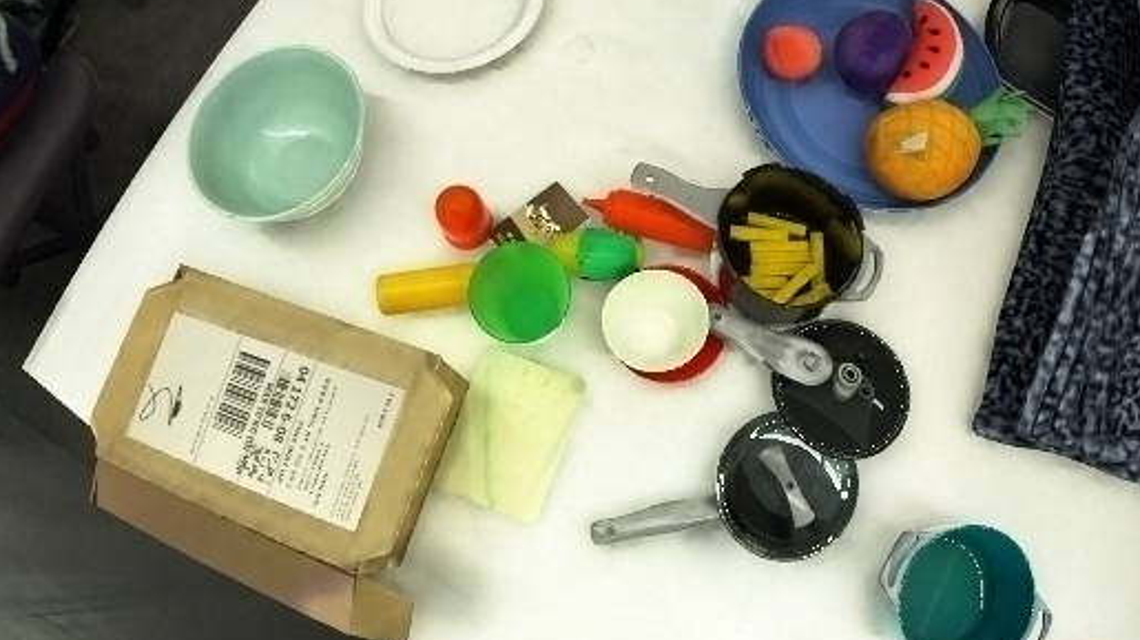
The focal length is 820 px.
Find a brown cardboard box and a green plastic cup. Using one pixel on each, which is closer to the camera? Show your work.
Brown cardboard box: pixel (339, 441), depth ~ 56.7 cm
Green plastic cup: pixel (530, 308), depth ~ 68.0 cm
Depths: 56.7 < 68.0
Answer: brown cardboard box
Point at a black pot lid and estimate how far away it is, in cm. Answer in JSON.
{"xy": [840, 377], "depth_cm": 58.3}
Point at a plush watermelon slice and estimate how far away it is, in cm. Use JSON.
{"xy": [944, 52], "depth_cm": 60.7}
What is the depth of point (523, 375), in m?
0.67
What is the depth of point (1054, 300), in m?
0.57
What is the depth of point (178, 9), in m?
1.80
